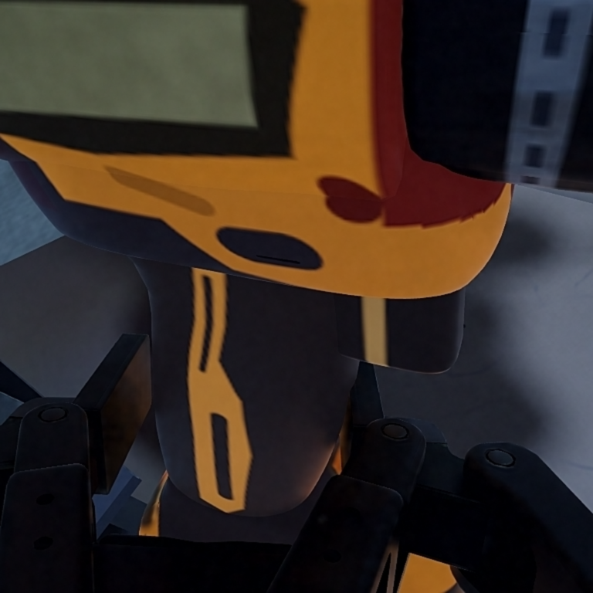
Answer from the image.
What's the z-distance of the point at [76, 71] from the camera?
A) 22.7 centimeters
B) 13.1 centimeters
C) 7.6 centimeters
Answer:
C)
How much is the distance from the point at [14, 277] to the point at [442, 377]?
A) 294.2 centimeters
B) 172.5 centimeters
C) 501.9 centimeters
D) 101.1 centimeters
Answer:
B)
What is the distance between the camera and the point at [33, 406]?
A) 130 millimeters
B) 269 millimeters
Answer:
A)
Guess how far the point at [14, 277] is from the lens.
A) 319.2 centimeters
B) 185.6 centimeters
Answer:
B)
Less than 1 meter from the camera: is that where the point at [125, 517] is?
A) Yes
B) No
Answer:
A)
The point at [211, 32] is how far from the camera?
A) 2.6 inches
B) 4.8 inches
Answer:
A)
